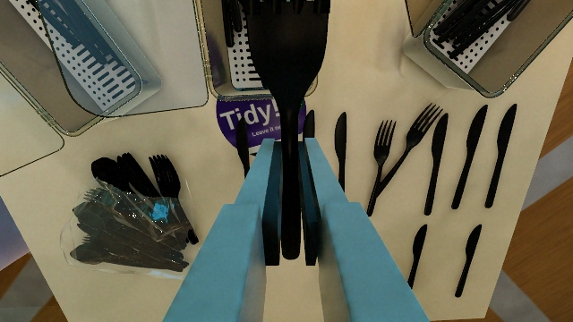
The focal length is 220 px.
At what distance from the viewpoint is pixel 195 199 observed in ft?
1.10

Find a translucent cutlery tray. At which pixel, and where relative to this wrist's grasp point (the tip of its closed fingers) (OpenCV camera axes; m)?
(519, 34), offset (0.251, -0.135, 0.153)

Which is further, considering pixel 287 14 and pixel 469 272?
pixel 469 272

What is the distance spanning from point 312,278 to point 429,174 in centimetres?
26.0

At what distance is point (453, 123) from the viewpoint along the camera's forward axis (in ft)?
0.99

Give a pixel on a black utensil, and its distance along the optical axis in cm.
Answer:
(445, 34), 25.3 cm

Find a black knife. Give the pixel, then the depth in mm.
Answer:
(242, 141), 303 mm

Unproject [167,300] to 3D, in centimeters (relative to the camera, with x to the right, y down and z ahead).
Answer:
(-21.8, 25.7, 40.2)

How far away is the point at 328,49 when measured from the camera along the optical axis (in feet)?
0.88

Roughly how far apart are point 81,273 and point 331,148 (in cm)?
47.4

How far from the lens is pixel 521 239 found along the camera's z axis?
1280mm

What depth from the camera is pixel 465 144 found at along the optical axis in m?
0.31

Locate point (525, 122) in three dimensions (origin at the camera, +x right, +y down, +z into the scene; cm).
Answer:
(33.1, -5.3, 30.3)

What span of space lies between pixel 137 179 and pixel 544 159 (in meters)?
1.73

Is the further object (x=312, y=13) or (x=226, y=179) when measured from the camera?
(x=226, y=179)

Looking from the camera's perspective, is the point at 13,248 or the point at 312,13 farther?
the point at 13,248

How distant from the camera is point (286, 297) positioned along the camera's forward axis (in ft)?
1.32

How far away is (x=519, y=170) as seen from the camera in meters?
0.33

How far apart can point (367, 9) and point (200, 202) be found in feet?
1.11

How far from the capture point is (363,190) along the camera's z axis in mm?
333
